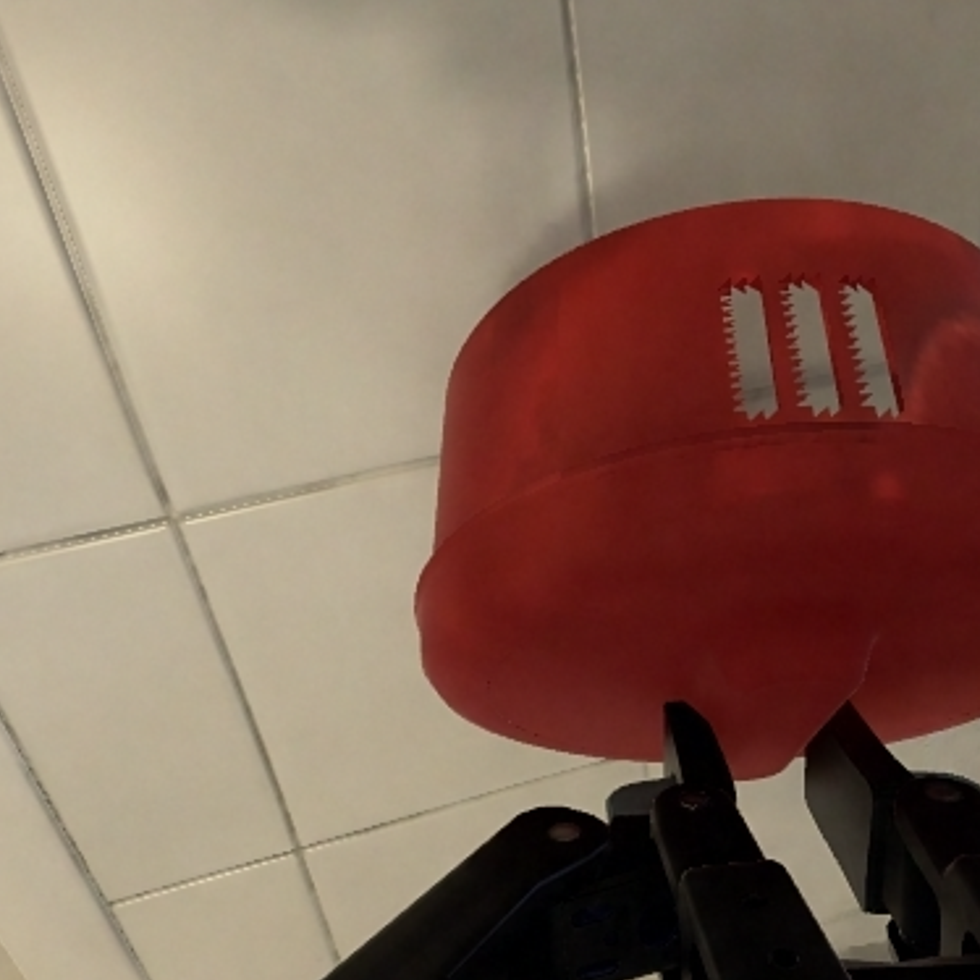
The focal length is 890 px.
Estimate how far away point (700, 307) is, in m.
0.127
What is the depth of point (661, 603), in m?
0.126
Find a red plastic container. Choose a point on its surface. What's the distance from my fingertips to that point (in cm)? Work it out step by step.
Where the fingertips would meet: pixel (754, 746), depth ≈ 16.9 cm
Red plastic container: pixel (837, 567), depth ≈ 11.7 cm
Forward = object depth − fingertip depth = 11.7 − 16.9 = -5.2 cm
Right of the fingertips ≈ 0.1 cm
Down from the fingertips ≈ -3.2 cm
Total distance = √(forward² + right² + down²) = √((-5.2)² + 0.1² + (-3.2)²) = 6.1 cm
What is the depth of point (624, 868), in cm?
11.7
